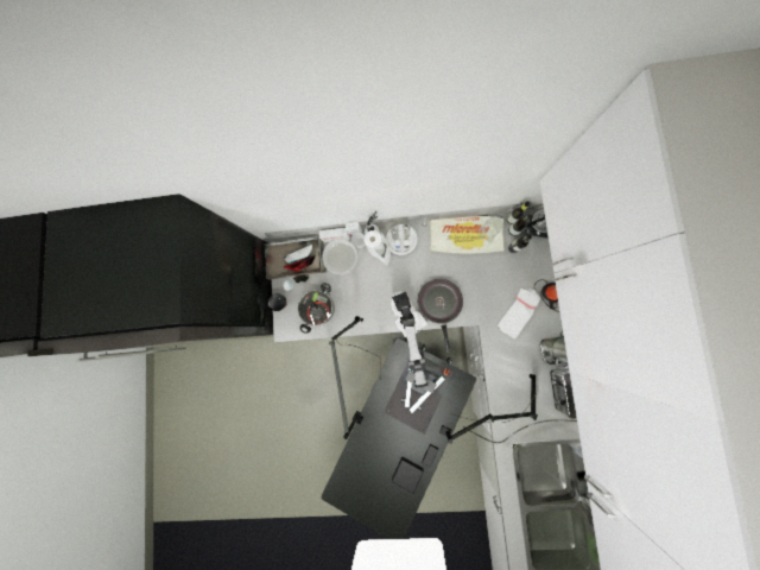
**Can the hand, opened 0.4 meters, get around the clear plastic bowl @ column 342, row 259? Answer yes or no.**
Yes.

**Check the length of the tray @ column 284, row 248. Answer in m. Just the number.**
0.41

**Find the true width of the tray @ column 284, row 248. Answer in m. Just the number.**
0.28

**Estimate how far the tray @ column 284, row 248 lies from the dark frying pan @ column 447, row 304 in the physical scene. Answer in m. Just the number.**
1.26

